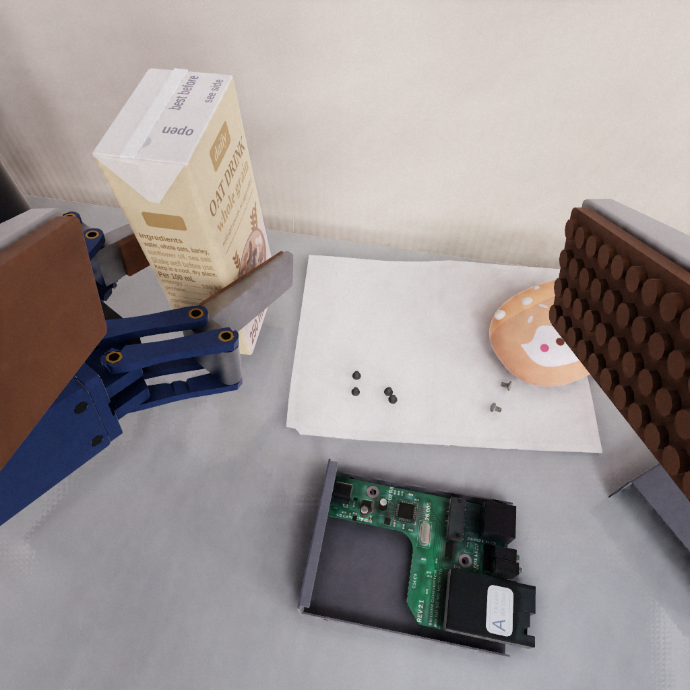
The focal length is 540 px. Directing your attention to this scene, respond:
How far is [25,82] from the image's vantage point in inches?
13.49

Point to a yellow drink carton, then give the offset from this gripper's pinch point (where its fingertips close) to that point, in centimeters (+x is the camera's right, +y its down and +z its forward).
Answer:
(170, 209), offset (-6.5, -3.5, 11.3)

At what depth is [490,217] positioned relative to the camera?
0.363m

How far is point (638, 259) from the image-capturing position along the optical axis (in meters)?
0.066

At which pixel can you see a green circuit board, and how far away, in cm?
[424,518], 27.2 cm

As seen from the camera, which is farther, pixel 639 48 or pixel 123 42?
pixel 123 42

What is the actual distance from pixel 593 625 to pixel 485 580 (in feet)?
0.184

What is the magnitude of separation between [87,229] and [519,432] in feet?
0.806

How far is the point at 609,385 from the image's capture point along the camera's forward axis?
0.234 feet

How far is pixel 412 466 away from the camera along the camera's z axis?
293 millimetres

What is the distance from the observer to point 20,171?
41.1 cm

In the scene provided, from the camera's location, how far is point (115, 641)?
0.248 metres

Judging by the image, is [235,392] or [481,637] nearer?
[481,637]

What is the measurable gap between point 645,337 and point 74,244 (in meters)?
0.078

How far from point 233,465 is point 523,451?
158 mm

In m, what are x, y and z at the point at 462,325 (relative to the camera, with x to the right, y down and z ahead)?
(0.073, -0.012, 0.340)

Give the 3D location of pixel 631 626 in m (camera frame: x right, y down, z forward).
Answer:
(0.133, 0.130, 0.252)

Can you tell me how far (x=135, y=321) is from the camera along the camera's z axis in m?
0.223

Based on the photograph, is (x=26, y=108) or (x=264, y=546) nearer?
(x=264, y=546)
